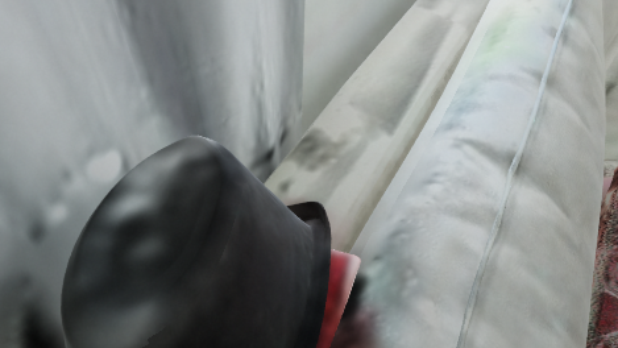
Input: Which sits closer to the camera, the beige sofa backrest at (x=471, y=342) or point (x=533, y=257), in this frame?
Output: beige sofa backrest at (x=471, y=342)
Input: Which sits closer to the camera, point (x=551, y=133) or point (x=208, y=334), in this frame?
Output: point (x=208, y=334)
Input: Which sits closer to the camera, point (x=502, y=36) or point (x=449, y=245), in this frame?
Output: point (x=449, y=245)
Input: Which sits closer to the camera, point (x=533, y=85) or point (x=405, y=282), in this frame?
Output: point (x=405, y=282)
Input: How much distance lies between point (x=449, y=245) and the beige sofa backrest at (x=471, y=342), point to point? [m] Number only.
Output: 0.071
